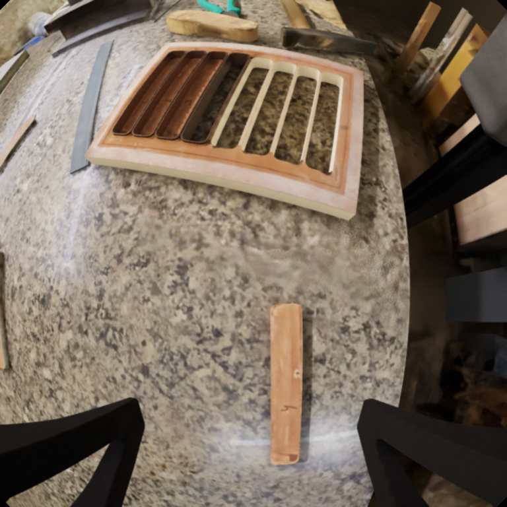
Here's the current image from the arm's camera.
[INFO] the long blue-grey strip at x=93, y=86 ahead of fingertips along the gripper's pointing direction: 160 millimeters
[INFO] hand-frame displacement to the tan wooden block at x=175, y=22: left by 103 millimeters, up by 350 millimeters and forward by 169 millimeters
[INFO] the brown wooden slat at x=292, y=346 depth estimate: 148 millimeters
